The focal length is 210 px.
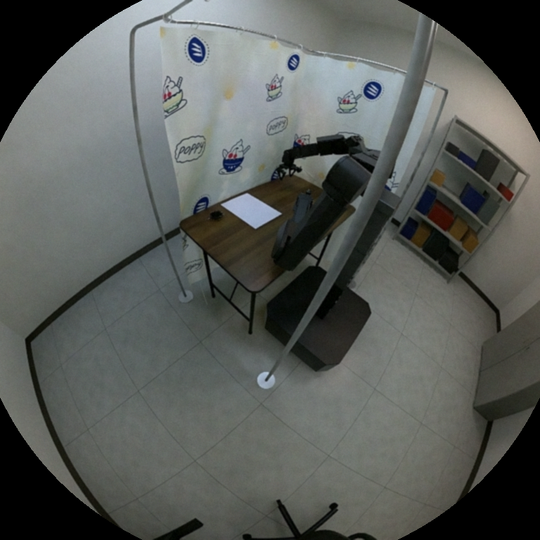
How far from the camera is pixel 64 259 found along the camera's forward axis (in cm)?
106.8

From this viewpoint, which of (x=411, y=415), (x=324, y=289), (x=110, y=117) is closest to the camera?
(x=324, y=289)

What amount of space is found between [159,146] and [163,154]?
0.273ft

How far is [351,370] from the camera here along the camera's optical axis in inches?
51.86

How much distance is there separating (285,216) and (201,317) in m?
0.955

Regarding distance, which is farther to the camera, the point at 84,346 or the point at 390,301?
the point at 390,301

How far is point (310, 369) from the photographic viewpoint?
1.308 meters

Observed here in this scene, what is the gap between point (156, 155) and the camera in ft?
4.205

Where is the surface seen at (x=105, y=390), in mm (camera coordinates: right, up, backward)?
(-1180, -867, -961)

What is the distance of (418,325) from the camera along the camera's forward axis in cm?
160.1

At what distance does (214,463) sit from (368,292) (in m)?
1.866

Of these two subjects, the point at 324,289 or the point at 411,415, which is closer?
the point at 324,289

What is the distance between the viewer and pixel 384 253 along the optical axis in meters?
2.182

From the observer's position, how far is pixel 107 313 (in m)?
1.332

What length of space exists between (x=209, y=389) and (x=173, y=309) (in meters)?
0.684

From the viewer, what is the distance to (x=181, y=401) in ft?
3.472

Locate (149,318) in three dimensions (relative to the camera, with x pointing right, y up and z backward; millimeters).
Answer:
(-943, -377, -1390)

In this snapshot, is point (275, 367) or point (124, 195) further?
point (124, 195)

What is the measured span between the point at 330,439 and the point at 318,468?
8.94 inches

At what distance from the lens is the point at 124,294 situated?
4.826 feet

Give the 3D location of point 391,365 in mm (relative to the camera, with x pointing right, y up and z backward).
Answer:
(993, -775, -1346)

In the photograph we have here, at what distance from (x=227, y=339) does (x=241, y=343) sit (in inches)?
4.08

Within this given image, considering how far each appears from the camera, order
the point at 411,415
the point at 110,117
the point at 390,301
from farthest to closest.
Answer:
the point at 390,301, the point at 411,415, the point at 110,117
